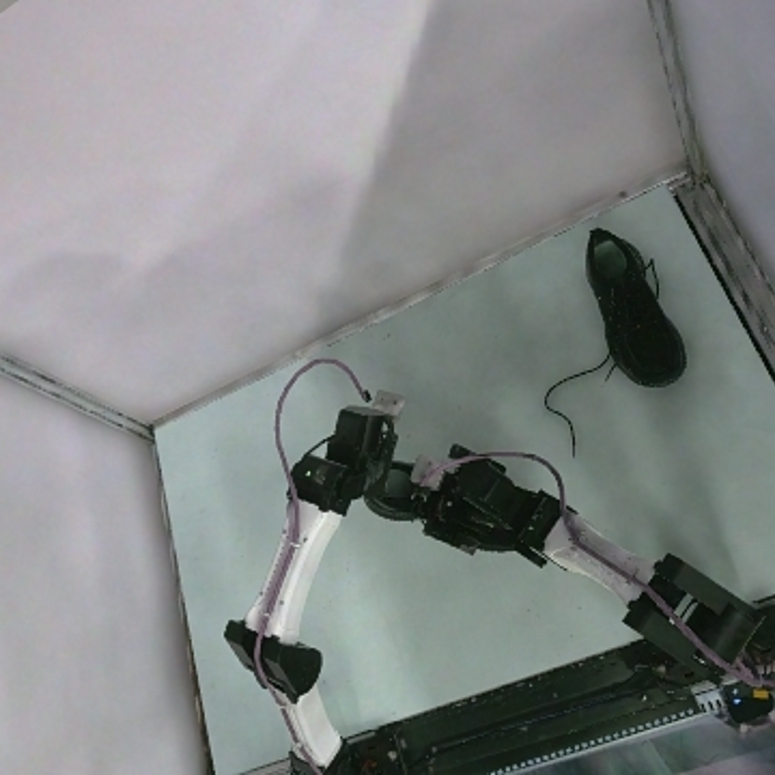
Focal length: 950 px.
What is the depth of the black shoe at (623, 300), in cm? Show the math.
Actual size: about 27.5 cm
Edges: (589, 233), (665, 384)
Size in pixels = sqrt((665 - 589)^2 + (384 - 233)^2) = 169 px
Depth = focal length * actual size / size in pixels = 950 * 27.5 / 169 = 154.6 cm
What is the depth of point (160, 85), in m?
1.24
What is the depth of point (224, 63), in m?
1.24
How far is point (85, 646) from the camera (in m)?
1.59
